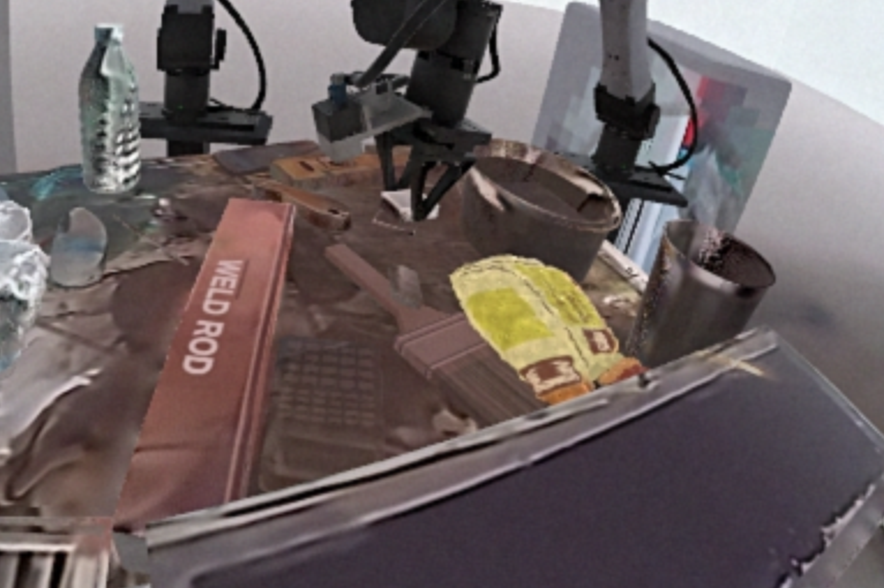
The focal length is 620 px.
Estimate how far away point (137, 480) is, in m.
0.29
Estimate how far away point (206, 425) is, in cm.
33.1
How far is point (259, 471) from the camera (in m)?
0.35
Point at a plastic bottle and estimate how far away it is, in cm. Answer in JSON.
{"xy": [118, 102], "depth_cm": 55.6}
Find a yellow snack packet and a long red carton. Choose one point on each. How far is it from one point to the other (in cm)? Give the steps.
Yellow snack packet: pixel (527, 333), depth ≈ 43.3 cm
Long red carton: pixel (204, 379), depth ≈ 36.0 cm
Offset in the image plane ≈ 21.2 cm
Depth offset = 43.3 - 36.0 = 7.3 cm
Distance = √(offset in the image plane² + depth offset²) = √(21.2² + 7.3²) = 22.4 cm
